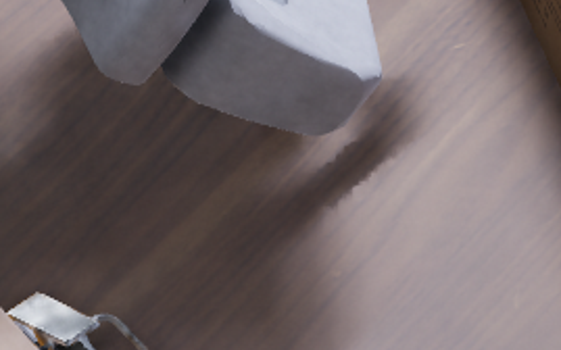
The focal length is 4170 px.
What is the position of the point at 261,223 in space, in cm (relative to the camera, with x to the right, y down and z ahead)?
(-0.7, 1.9, 165.2)

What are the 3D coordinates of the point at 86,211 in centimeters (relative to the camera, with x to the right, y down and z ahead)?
(-7.7, 1.5, 165.9)

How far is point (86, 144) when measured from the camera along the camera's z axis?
1.683 metres

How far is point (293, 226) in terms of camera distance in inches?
64.97

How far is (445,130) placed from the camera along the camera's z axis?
5.517 ft

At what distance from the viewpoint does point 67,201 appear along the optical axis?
166.3cm

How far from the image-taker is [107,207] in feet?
5.446

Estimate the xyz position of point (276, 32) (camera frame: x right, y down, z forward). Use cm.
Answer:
(-0.2, -5.3, 154.5)

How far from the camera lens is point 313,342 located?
161.0 cm

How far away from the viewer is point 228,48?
1.551 meters

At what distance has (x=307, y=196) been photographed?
1660 mm

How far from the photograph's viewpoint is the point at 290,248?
1642 mm

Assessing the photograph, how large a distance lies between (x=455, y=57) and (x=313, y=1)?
0.473 ft
